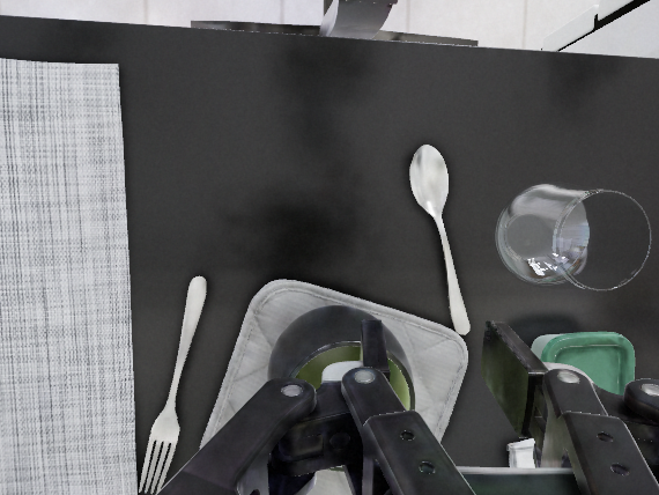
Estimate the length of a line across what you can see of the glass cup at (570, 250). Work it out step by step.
Actual size ≈ 7.7 cm
Endpoints: (569, 289), (574, 185)
Size in the image = √((574 - 569)² + (289 - 185)²) = 104 px
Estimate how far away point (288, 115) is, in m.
0.385
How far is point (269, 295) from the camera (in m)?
0.382
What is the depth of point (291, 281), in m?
0.384
